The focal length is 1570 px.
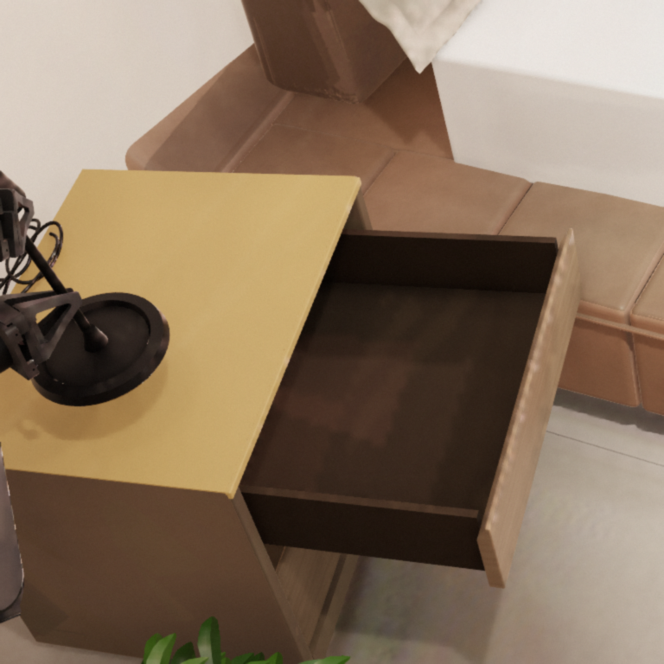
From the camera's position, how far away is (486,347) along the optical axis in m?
1.935

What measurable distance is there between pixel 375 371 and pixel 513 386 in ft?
0.581

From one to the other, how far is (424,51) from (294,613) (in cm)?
74.9

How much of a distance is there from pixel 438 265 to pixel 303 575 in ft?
1.390

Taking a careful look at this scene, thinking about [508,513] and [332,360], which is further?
[332,360]

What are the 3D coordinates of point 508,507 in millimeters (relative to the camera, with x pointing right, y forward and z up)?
(191, 1700, -190)

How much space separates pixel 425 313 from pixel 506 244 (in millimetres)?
144

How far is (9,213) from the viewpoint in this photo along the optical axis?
1.538 m

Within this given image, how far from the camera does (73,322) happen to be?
178.1cm

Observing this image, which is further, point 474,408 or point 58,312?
point 474,408

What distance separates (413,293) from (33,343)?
560 mm

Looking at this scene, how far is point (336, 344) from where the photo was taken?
199.8cm

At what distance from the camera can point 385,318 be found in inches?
79.14

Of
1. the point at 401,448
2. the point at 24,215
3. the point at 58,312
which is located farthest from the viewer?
the point at 401,448

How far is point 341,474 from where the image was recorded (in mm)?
1849

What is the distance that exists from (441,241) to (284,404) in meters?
0.281

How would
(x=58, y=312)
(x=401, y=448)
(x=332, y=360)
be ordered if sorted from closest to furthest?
(x=58, y=312) < (x=401, y=448) < (x=332, y=360)

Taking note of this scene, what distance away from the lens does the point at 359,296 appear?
2048mm

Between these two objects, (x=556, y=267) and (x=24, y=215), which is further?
(x=556, y=267)

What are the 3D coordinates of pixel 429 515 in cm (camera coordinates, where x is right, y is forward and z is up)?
(10.3, 167.1, -19.5)

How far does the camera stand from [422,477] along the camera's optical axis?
1817 mm

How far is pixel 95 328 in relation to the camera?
67.98 inches

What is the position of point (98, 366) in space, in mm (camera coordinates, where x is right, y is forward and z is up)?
(-255, 1721, -37)
